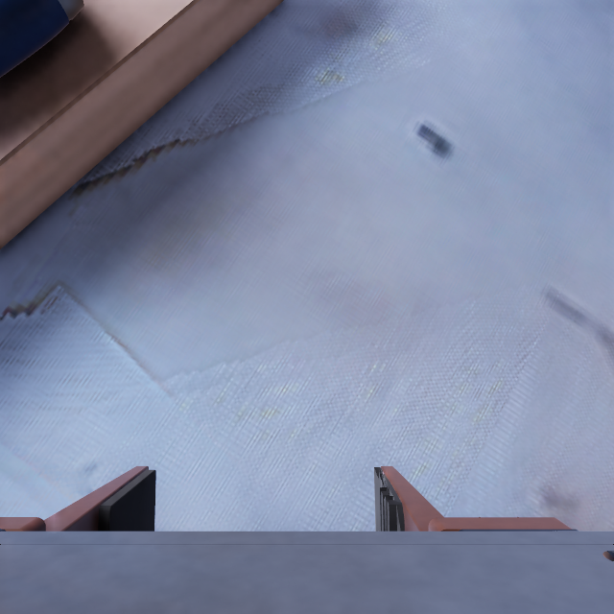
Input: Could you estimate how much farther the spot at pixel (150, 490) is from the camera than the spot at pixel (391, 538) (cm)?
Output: 7.0 cm
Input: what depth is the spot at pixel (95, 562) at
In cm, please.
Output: 6.7 cm
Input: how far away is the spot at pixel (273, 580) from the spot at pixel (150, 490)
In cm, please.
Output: 9.8 cm
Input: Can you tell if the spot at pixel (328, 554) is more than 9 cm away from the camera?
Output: no
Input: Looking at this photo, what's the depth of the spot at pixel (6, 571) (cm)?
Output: 6.4 cm
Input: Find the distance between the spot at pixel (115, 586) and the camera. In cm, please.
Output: 6.0 cm
